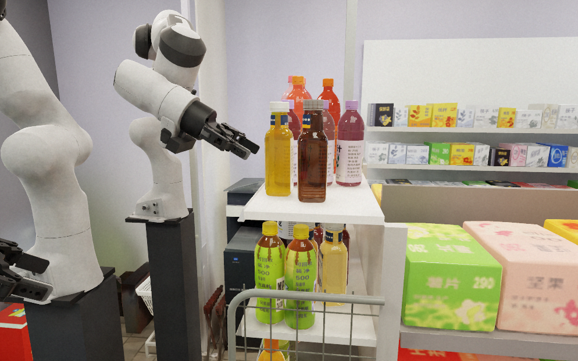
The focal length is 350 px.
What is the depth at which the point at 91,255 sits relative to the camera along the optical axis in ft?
2.80

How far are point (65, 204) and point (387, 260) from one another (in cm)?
69.5

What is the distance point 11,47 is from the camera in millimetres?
717

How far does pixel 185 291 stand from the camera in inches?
55.36

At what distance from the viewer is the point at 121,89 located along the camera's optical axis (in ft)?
2.41

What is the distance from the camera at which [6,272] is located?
42.6 cm

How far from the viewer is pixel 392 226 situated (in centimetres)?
63.1

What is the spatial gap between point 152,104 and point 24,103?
26.9 cm

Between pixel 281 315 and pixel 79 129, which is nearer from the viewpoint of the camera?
pixel 281 315

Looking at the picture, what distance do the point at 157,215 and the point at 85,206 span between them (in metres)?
0.52

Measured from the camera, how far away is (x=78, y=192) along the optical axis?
80.2cm

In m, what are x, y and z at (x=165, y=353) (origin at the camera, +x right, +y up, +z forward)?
(-0.515, -0.724, 1.472)

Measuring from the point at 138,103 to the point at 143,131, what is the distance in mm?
539

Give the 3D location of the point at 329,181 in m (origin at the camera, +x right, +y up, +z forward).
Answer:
(0.099, -0.003, 0.848)

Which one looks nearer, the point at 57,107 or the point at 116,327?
the point at 57,107

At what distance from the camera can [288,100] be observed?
32.13 inches

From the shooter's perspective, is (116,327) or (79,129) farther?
(116,327)
